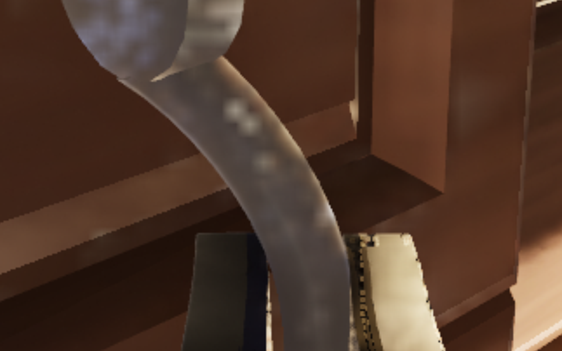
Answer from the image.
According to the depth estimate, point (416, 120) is 6.3 inches from the camera.
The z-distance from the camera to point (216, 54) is 4.0 inches.
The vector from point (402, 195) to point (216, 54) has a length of 2.4 inches.
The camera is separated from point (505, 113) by 6.6 inches.
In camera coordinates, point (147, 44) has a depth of 3.8 inches.
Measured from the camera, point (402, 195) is 6.3 inches away.
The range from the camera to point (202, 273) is 4.6 inches.
